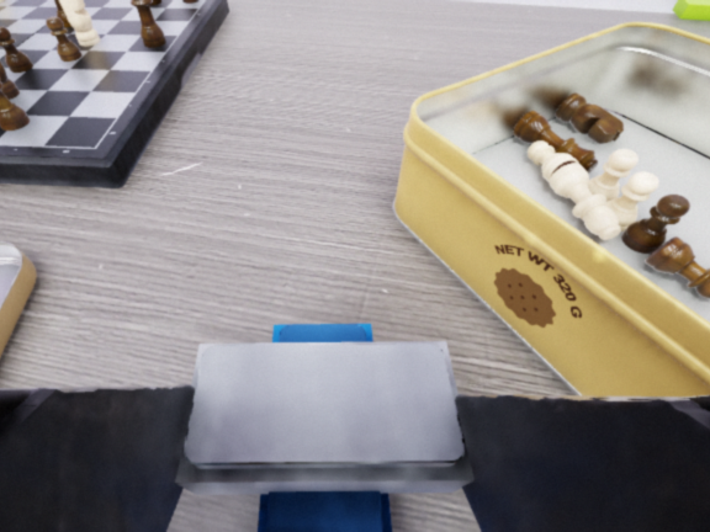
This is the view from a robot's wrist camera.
1. depth of the dark brown chess pawn seen at (19,63)
(Unit: centimetres) No need to be exact.
That's 26 centimeters.
2. What's the difference between how far the spot at (276,58) is and how far the spot at (297,511) is from the camera, in centimetres? No need to be exact.
I'd say 24 centimeters.
3. Which of these two is further from the camera: the spot at (404,86), the spot at (70,285)?
It would be the spot at (404,86).
4. Could you estimate how far the spot at (514,241) is from the camera, in centimetres? No need to be exact.
About 15 centimeters from the camera.
5. is the spot at (619,83) closer than 50 centimeters to the camera
(Y/N)
Y
